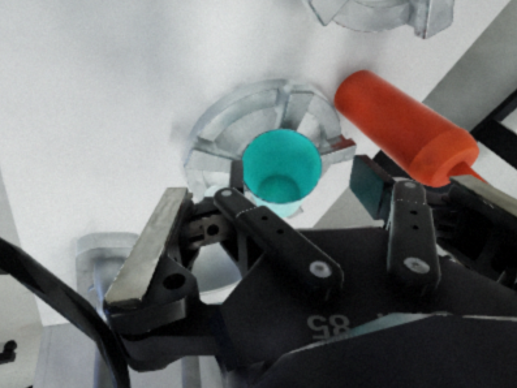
the red squeeze bottle @ <386, 112> from gripper fingertips ... 6.5 centimeters.
lateral correction for pixel <67, 251> ... Left.
vertical error from the tool axis to the teal cup @ <285, 181>, wrist view ... Down by 3.5 centimeters.
pixel <362, 59> lateral side vs the fingertips ... Right.
the teal cup @ <285, 181> depth value ... 22.9 centimeters.
